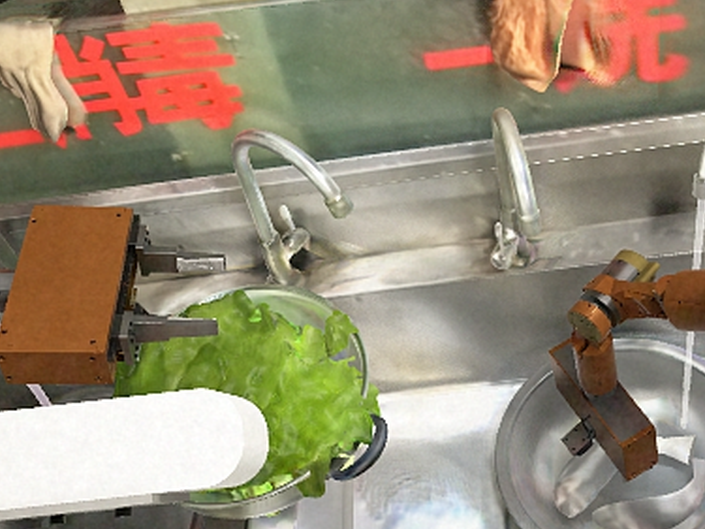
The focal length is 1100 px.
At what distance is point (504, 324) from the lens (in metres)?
1.363

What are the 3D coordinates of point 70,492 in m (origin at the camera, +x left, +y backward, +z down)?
(0.120, -0.486, 0.098)

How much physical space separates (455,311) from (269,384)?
0.291 metres

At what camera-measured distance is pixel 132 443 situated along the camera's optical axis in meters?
0.485

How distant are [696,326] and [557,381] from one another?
0.343m

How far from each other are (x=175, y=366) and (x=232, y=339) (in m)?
0.065

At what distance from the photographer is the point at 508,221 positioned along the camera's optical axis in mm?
1243

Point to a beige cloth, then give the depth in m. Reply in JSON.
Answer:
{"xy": [29, 57], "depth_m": 1.206}

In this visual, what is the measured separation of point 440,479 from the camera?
54.89 inches

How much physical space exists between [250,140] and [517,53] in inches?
11.31

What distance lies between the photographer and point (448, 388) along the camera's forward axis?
146.6cm

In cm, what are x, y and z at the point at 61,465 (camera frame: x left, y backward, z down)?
(12.5, -48.9, 8.7)

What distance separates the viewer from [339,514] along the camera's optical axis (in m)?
1.354

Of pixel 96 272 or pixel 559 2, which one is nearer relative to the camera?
pixel 96 272

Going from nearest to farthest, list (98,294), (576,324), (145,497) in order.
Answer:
(145,497) → (98,294) → (576,324)

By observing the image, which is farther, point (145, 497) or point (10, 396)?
point (10, 396)

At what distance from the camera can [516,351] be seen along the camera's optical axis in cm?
140.6

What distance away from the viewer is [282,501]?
1.111 metres
